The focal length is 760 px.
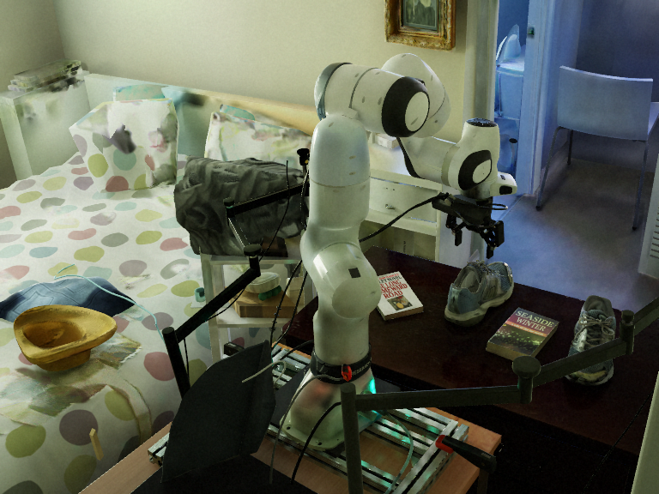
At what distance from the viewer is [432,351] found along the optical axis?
1811 millimetres

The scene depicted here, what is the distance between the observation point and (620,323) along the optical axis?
1217 mm

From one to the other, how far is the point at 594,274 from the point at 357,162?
2492mm

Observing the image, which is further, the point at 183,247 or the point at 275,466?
the point at 183,247

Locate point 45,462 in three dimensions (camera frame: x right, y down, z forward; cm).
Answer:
(-79.7, 60.6, 213.1)

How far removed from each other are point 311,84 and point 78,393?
5.671ft

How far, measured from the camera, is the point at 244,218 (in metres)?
2.08

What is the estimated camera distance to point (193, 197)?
2078 millimetres

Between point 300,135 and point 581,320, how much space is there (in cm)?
194.5

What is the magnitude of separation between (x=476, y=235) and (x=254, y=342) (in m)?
1.24

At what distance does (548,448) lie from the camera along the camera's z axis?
161.4 cm

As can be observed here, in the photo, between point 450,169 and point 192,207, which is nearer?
point 450,169

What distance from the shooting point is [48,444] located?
2164mm

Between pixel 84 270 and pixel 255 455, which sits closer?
pixel 255 455

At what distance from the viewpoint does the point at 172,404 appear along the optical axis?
2.46m

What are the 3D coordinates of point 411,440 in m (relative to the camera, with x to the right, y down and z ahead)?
(0.160, 0.378, 1.482)

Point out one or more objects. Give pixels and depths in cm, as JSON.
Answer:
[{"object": "yellow hat", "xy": [39, 336], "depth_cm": 249.8}, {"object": "grey shoe", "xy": [483, 292], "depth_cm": 188.8}, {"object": "book", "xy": [526, 330], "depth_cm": 181.1}]

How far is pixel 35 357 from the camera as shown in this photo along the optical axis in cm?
228.1
